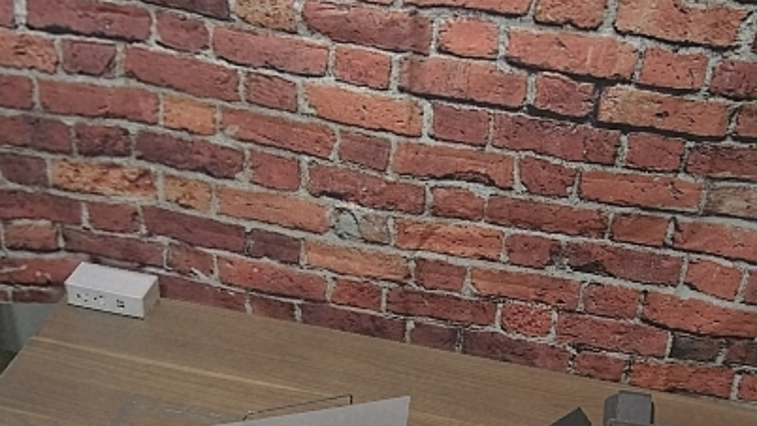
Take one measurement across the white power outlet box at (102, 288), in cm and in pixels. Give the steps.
Actual size ~ 15.3 cm
Opposite edges: (66, 281), (157, 299)
Apparent size = sqrt((157 - 66)**2 + (299 - 281)**2) = 93 px
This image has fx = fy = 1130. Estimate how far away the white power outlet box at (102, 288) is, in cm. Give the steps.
Distance = focal length * actual size / apparent size = 1130 * 15.3 / 93 = 185.9 cm
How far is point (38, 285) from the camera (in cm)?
201.5
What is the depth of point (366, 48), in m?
1.64
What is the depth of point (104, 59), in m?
1.74
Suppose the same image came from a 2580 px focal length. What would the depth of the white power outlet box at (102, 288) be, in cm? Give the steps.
Distance = focal length * actual size / apparent size = 2580 * 15.3 / 93 = 424.5 cm
